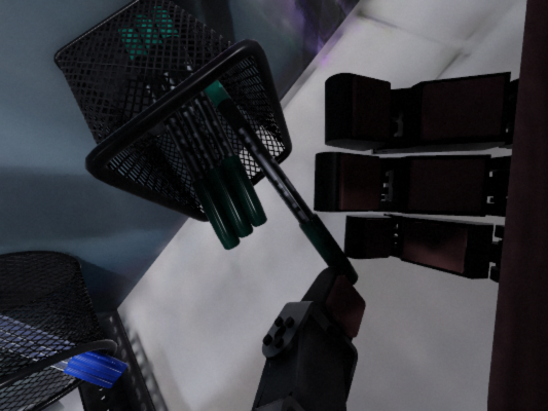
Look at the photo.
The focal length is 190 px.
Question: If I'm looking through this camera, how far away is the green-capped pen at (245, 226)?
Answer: 129 millimetres

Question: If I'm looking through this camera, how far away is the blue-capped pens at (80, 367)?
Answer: 181 millimetres

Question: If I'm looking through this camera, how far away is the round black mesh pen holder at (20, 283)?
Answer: 205 millimetres

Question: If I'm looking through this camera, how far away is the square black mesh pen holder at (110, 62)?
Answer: 132 millimetres

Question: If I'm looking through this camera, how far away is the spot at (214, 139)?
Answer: 126 millimetres

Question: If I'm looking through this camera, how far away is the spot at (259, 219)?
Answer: 129 millimetres

